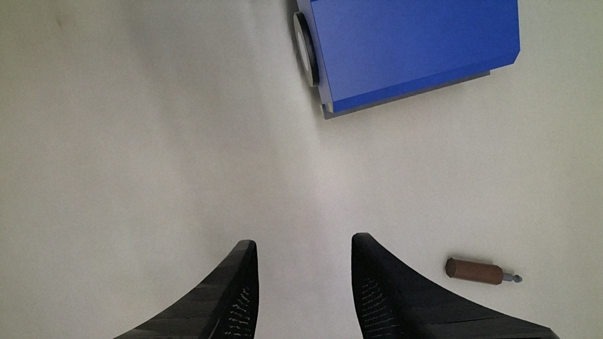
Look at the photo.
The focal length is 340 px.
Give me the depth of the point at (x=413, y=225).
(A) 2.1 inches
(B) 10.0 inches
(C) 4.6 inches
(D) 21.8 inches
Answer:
(B)
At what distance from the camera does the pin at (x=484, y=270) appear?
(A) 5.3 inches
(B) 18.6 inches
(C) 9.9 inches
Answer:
(C)
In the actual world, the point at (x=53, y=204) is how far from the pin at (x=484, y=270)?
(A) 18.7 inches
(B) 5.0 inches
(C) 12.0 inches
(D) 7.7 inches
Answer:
(C)
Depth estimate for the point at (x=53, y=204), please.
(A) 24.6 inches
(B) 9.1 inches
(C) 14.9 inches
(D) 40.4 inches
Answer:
(B)
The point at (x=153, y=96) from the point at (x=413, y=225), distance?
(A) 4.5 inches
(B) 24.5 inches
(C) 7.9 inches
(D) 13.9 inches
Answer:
(C)
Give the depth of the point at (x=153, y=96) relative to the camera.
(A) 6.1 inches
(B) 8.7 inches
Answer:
(B)
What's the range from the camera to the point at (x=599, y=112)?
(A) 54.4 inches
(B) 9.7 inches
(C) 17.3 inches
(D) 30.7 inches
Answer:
(B)
